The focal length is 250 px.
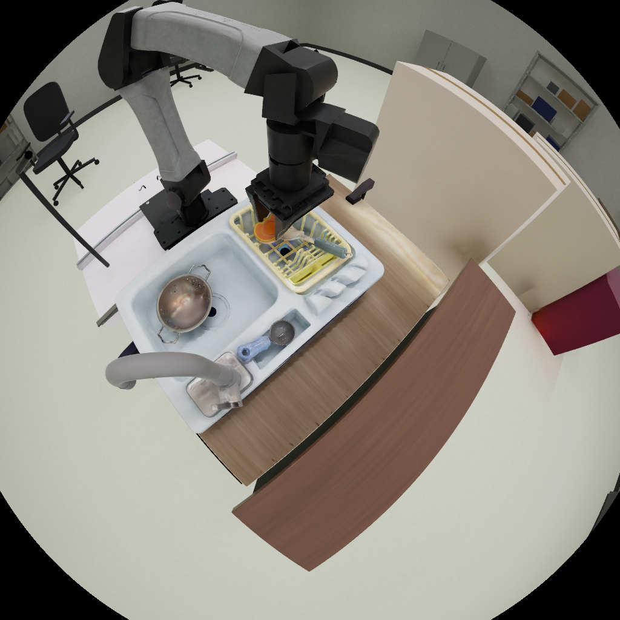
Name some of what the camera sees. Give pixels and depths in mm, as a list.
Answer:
- metal colander [187, 307]: 387 mm
- spatula [290, 234]: 432 mm
- yellow dish rack [304, 276]: 409 mm
- blue handled spoon [283, 338]: 348 mm

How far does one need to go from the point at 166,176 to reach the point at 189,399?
364 mm

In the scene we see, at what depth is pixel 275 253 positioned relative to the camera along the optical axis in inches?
17.36

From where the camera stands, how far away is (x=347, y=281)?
0.36 meters

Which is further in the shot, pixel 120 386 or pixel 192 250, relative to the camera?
pixel 192 250

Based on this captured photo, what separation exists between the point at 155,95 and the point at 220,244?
0.929ft

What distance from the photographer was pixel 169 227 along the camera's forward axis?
0.47 m

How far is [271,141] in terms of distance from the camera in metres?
0.23

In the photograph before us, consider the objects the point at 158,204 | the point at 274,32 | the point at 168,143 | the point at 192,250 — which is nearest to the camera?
the point at 274,32

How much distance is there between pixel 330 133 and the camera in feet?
0.66

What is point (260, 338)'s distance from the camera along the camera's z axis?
1.045 ft

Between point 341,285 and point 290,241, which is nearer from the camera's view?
point 341,285

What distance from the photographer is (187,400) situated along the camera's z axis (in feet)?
0.96

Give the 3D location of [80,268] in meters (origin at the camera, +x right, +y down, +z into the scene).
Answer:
(-0.613, -0.111, 0.454)

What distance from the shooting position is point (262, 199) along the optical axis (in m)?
0.31

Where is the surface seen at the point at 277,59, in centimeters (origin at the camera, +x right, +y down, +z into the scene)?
(-2.7, -21.0, 12.9)

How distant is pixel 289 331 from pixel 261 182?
21.6 centimetres

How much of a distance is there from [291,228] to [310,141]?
0.22m
